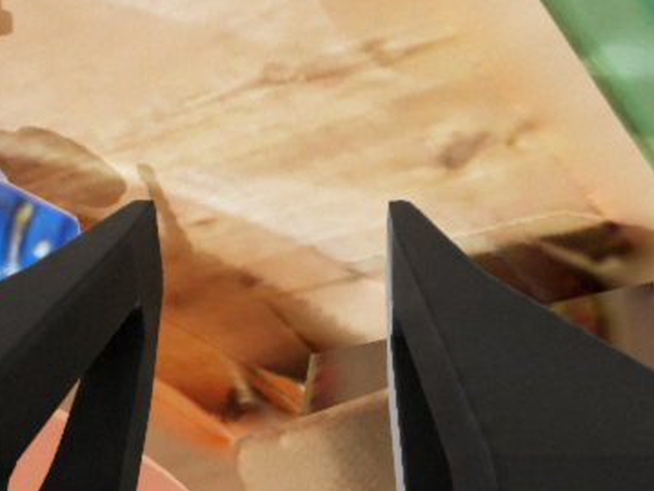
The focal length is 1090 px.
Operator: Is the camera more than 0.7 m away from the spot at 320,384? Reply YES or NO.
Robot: NO
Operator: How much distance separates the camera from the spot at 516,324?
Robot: 0.09 m
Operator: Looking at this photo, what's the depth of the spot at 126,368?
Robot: 0.13 m
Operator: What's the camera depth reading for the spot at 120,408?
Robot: 0.13 m
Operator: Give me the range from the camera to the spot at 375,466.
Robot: 0.29 m
